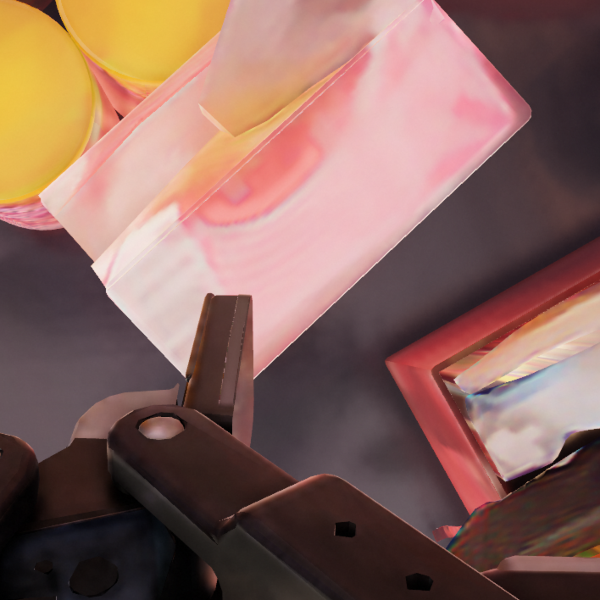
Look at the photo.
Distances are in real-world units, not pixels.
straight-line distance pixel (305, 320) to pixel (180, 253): 0.033 meters
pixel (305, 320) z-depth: 0.242 meters
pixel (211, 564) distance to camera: 0.097 meters
